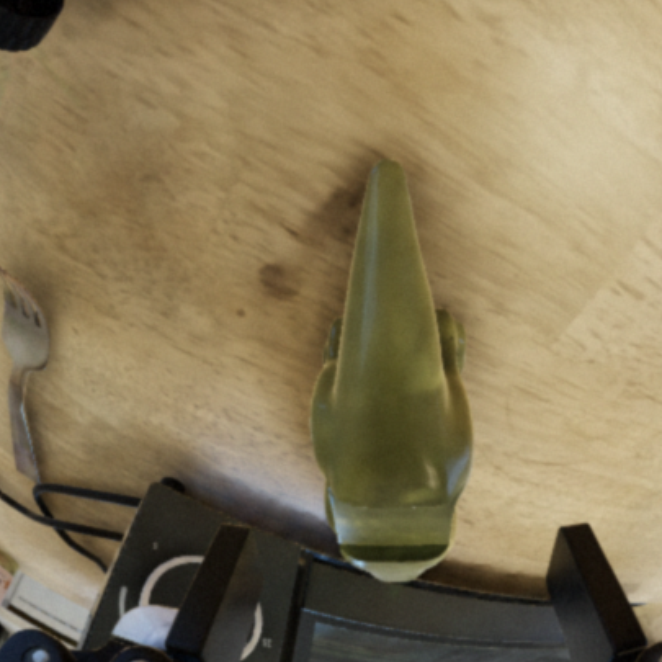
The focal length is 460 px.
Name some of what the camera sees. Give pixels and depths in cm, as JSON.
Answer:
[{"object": "silver fork", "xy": [17, 339], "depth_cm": 17.3}, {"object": "green toy animal", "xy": [417, 448], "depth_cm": 9.9}]

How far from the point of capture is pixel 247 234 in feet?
0.428

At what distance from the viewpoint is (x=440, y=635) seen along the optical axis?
183mm

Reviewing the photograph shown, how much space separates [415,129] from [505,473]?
0.479 ft

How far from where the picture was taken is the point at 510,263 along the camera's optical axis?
0.409ft

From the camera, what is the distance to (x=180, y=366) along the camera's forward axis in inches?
6.53

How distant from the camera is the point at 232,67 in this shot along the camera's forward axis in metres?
0.103

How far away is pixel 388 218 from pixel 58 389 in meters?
0.178

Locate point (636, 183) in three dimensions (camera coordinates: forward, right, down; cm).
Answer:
(10.5, 8.8, -3.9)

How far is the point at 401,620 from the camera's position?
0.598 ft

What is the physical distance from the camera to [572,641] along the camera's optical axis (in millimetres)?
73

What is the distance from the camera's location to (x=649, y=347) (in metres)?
0.137

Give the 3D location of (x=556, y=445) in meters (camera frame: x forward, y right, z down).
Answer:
(0.169, 0.089, 0.051)

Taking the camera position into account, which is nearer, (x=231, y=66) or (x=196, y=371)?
(x=231, y=66)

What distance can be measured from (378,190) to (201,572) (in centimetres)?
9.3

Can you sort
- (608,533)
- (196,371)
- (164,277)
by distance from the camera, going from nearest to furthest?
(164,277) < (196,371) < (608,533)

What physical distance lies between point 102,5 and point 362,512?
15.8 cm

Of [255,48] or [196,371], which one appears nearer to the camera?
[255,48]
